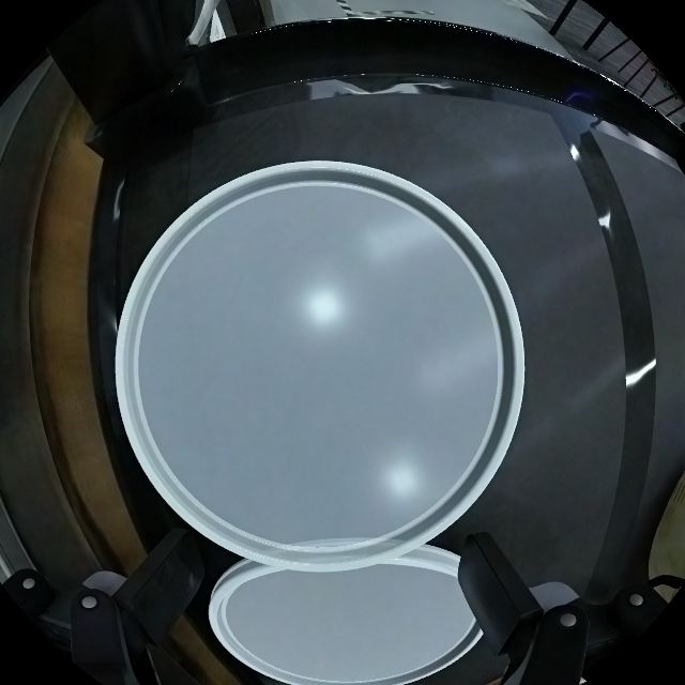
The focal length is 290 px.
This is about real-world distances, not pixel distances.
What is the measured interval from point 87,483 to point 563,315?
26.4 cm

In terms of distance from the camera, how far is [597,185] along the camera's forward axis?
0.08 meters

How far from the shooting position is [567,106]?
0.08 metres

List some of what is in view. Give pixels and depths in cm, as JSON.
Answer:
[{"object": "plastic lids", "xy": [368, 300], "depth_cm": 7.3}]

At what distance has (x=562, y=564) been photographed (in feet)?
0.25

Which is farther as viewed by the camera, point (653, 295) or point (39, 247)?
point (39, 247)

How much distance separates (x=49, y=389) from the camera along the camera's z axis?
109 millimetres

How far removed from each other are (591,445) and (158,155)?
0.671 feet

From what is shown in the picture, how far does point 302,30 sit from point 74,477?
10.05 inches

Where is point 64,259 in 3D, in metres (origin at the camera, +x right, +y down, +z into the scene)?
(-0.199, -0.059, 0.132)

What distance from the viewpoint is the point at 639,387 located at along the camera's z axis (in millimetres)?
78

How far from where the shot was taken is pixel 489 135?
0.08m

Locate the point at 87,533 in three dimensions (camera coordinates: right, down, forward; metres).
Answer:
(-0.158, 0.118, 0.099)

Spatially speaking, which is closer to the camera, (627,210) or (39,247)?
(627,210)

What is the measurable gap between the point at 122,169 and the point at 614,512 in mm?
272

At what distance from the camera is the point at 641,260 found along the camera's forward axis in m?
0.08

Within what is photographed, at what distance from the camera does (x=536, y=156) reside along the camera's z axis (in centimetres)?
8.0
